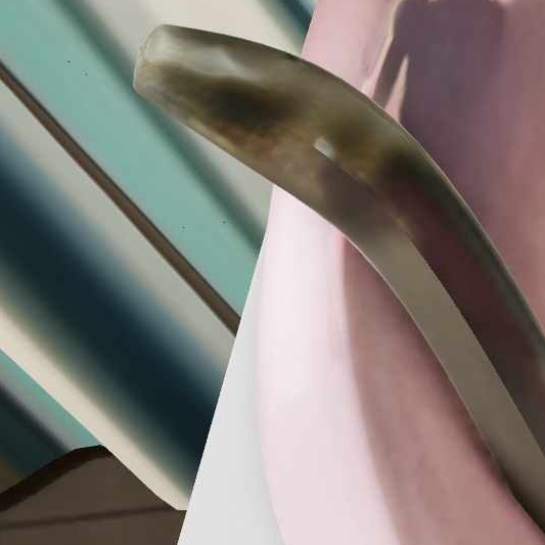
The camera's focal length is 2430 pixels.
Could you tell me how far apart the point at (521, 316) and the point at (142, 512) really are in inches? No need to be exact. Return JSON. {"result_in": 47}
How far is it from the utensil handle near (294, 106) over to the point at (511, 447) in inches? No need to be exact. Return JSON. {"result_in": 3}
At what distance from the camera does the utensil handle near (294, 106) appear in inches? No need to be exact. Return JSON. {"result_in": 18}
